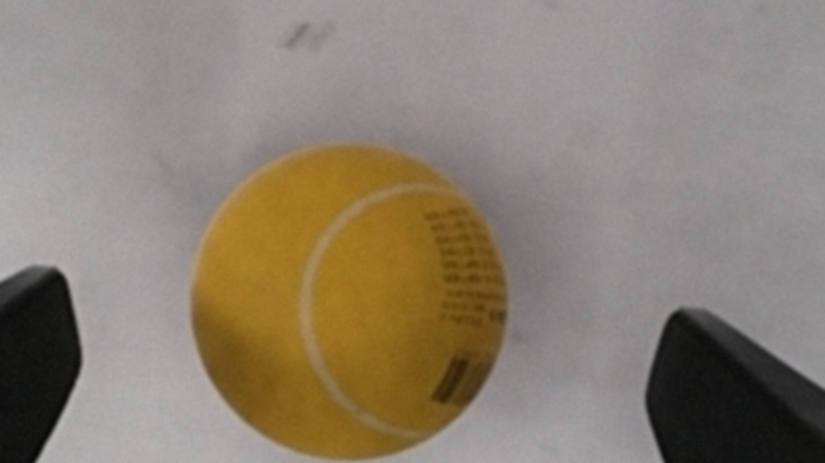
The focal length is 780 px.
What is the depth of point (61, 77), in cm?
16.8
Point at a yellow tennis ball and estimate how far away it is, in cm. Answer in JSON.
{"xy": [392, 311], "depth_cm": 11.7}
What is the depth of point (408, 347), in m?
0.119
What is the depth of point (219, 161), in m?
0.171
